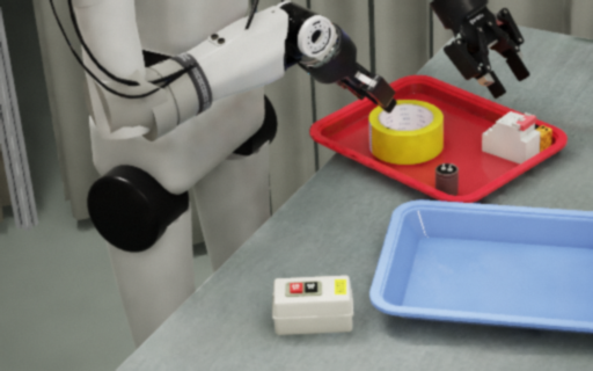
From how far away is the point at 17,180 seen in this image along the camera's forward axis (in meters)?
3.324

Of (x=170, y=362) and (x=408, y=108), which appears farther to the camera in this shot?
(x=408, y=108)

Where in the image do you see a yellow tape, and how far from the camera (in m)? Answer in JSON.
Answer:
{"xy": [395, 143], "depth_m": 2.077}

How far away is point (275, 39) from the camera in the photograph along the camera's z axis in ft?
6.163

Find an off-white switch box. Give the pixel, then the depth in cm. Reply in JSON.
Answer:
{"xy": [313, 313], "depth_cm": 175.0}

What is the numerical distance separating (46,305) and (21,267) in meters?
0.173

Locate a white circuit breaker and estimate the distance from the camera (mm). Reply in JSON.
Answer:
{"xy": [509, 139], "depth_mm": 2073}

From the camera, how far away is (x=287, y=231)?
1.968 metres

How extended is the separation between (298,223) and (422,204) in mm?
176

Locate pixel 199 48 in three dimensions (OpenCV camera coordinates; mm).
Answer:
(-126, -179, 1866)

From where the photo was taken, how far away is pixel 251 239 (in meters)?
1.956

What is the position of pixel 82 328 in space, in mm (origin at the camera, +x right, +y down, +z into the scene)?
(-456, 305, 3057)

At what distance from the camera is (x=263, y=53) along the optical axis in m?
1.868

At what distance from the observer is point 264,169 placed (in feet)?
7.464

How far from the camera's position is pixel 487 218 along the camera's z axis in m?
1.919

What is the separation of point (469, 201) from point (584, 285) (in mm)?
224

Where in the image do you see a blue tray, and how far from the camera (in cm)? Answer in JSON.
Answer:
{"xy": [522, 257], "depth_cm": 187.8}

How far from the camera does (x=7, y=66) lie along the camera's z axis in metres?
3.194

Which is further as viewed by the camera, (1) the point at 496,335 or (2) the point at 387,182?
(2) the point at 387,182

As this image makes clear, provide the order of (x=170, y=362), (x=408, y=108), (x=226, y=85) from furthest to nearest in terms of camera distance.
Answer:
(x=408, y=108), (x=226, y=85), (x=170, y=362)

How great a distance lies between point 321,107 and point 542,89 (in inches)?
25.72
